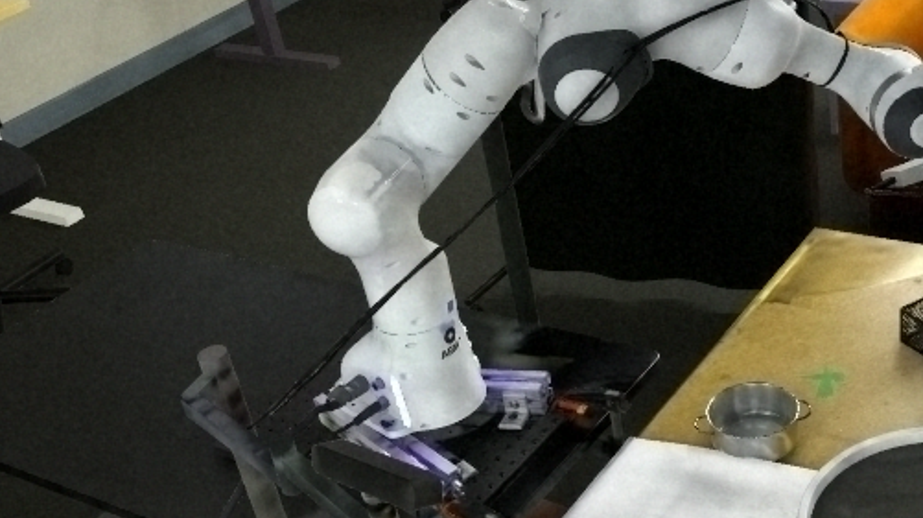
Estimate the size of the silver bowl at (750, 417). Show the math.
True size ≈ 12.6 cm
Edge pixels: (711, 399), (795, 441)
Size in the image = sqrt((795 - 711)^2 + (441 - 399)^2) = 94 px
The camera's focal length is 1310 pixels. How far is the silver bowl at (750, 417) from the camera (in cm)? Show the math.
Distance = focal length * true size / size in the image = 1310 * 12.6 / 94 = 175.6 cm
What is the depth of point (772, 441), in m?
1.678
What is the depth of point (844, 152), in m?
3.354
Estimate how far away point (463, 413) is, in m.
1.741
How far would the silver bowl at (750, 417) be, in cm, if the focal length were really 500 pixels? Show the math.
Distance = focal length * true size / size in the image = 500 * 12.6 / 94 = 67.0 cm
